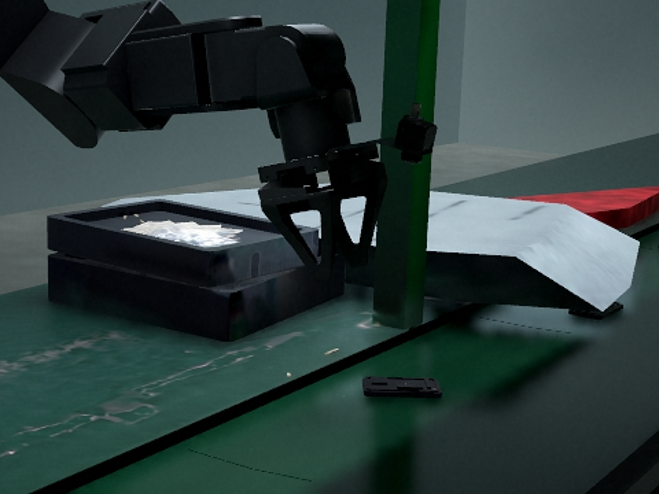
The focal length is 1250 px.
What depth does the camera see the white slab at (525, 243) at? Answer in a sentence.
The depth is 135.8 cm.
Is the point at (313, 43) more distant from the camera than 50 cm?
Yep.
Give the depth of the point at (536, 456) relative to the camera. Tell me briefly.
Roughly 96.5 cm from the viewpoint.
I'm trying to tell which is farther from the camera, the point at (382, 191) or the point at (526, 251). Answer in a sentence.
That's the point at (526, 251).
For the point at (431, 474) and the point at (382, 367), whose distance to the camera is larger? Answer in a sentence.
The point at (382, 367) lies farther out.
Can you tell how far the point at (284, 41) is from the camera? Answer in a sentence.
It's 99.8 cm away.
